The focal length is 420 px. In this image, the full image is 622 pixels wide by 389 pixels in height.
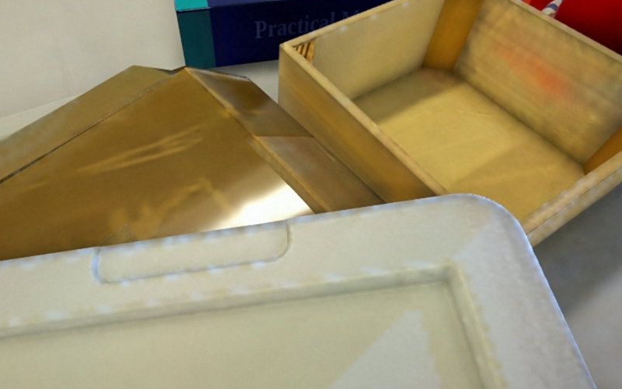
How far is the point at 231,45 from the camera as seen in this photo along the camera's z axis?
0.27m

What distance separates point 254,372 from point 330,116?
11.5 cm

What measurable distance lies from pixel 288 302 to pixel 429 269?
0.04 meters

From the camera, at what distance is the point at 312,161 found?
174mm

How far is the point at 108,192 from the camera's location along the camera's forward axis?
0.15 meters

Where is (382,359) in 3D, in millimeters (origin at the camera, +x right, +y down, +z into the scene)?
(19, 45, 123)

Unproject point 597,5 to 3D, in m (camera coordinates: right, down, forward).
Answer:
(0.147, -0.099, 0.233)

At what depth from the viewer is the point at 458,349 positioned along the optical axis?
0.12m

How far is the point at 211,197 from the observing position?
0.15m

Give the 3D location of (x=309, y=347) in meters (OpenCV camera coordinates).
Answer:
(-0.001, 0.044, 0.124)

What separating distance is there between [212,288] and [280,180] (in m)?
0.05

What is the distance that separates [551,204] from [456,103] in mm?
128

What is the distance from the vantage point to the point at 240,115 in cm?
17.2

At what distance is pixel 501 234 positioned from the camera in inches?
5.21

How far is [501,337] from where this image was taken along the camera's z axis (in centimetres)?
11.9

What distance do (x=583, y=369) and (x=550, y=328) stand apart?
1.1 centimetres

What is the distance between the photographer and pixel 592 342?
7.86 inches

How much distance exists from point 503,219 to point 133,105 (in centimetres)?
14.9
